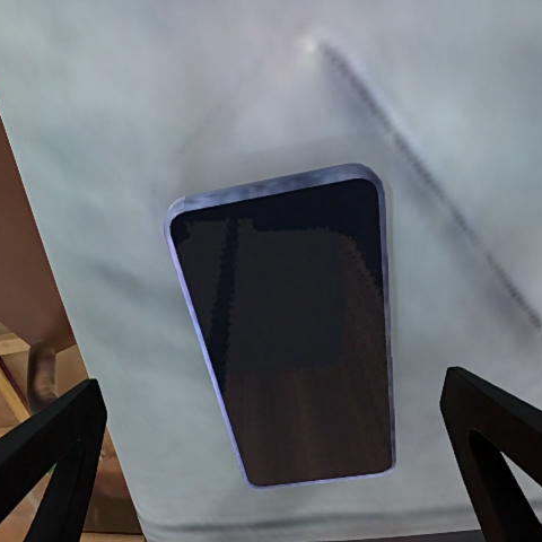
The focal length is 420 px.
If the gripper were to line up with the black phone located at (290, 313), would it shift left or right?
Right, I think.
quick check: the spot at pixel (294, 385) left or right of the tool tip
Right, no doubt.
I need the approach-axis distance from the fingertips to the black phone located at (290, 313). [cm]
Something like 5.3 centimetres.
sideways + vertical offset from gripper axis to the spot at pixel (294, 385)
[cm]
Move the gripper 1.5 centimetres to the right and 5.0 centimetres down.
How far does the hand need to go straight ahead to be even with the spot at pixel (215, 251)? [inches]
Something like 2.1 inches.
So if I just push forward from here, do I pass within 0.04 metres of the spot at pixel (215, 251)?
Yes.
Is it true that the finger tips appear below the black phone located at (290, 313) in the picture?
Yes.
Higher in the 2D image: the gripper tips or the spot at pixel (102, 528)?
The gripper tips are higher in the 2D image.
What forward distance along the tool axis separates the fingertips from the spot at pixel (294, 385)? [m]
Roughly 0.053 metres ahead of the tips.
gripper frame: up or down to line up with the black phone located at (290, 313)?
The gripper should go down.
